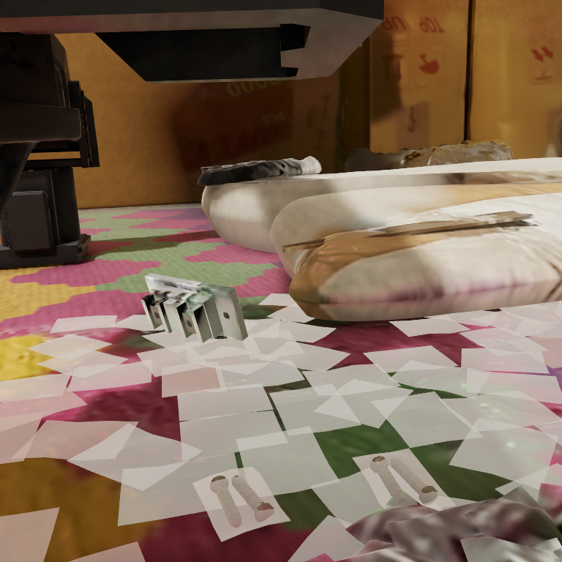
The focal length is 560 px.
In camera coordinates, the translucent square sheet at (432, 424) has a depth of 15.6 cm.
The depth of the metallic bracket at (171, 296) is 23.8 cm.
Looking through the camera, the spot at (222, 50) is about 9.3 cm away.
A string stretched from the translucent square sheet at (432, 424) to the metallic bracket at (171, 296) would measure 12.5 cm.
